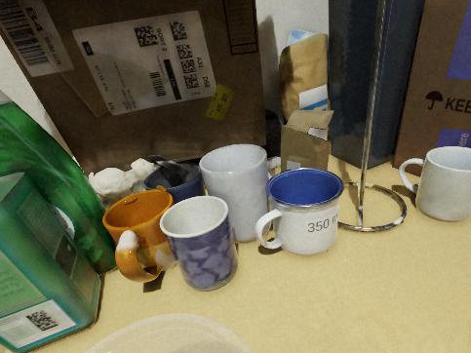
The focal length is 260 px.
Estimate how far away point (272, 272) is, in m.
0.33
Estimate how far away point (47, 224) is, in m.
0.26
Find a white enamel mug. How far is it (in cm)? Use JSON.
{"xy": [300, 197], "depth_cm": 39.4}
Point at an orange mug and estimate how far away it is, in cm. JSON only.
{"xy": [140, 242], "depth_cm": 30.5}
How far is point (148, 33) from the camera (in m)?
0.32
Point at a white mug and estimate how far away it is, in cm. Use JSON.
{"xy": [450, 176], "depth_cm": 33.1}
